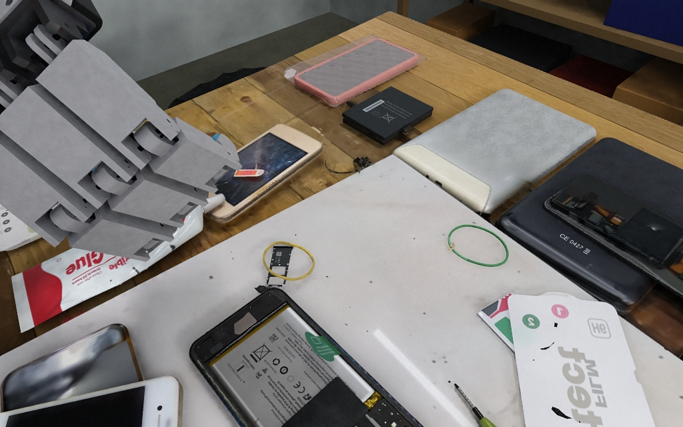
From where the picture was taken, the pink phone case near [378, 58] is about 59 centimetres away.
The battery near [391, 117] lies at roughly 50 centimetres from the camera.
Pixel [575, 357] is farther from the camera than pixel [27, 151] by 7 centimetres.
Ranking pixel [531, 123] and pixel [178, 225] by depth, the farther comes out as pixel [531, 123].
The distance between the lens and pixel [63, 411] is 25 centimetres.
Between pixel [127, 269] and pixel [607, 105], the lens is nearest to pixel [127, 269].
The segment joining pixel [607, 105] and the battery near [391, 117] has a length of 26 centimetres.
